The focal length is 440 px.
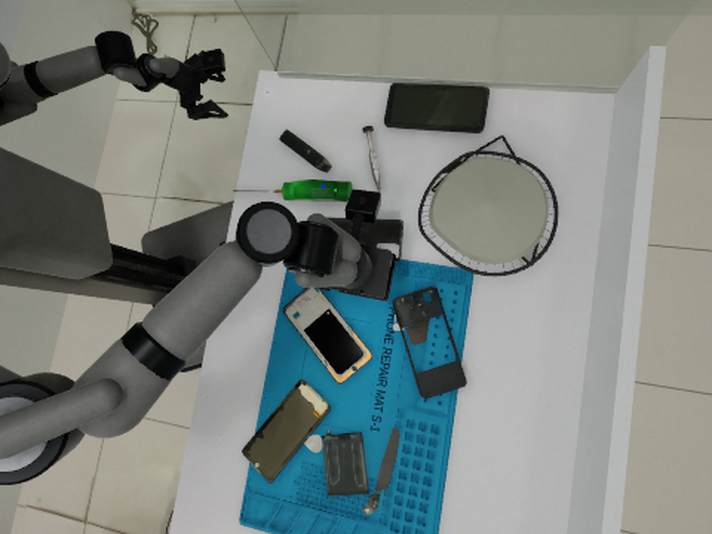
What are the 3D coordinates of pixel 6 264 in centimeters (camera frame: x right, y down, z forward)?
(-54.5, -0.3, 67.0)

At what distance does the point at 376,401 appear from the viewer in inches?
27.01

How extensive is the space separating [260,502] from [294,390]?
179 mm

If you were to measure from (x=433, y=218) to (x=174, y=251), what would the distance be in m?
1.057

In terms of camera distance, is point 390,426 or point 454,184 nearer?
point 454,184

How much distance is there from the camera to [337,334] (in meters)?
0.710

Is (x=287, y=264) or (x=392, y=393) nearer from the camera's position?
(x=287, y=264)

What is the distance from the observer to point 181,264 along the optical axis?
1.297 m

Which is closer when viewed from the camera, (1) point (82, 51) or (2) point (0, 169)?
(2) point (0, 169)

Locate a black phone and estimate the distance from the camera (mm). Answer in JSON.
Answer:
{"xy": [411, 110], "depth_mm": 742}

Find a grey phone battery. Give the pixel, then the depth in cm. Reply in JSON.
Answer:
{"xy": [337, 448], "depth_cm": 68.0}

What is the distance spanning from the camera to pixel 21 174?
0.669m

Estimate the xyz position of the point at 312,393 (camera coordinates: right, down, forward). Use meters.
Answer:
(-0.069, 0.201, 0.701)

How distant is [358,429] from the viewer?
684 millimetres

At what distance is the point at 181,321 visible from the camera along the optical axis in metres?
0.415

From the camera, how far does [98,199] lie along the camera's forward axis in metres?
0.833

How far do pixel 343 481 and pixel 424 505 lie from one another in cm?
12.3

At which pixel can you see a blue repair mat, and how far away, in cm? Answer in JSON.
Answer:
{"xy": [389, 390], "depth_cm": 68.5}

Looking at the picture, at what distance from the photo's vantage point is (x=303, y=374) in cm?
71.3

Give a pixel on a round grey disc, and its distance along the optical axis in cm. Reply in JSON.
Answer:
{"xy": [496, 209], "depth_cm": 58.9}

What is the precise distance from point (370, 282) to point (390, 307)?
126 mm
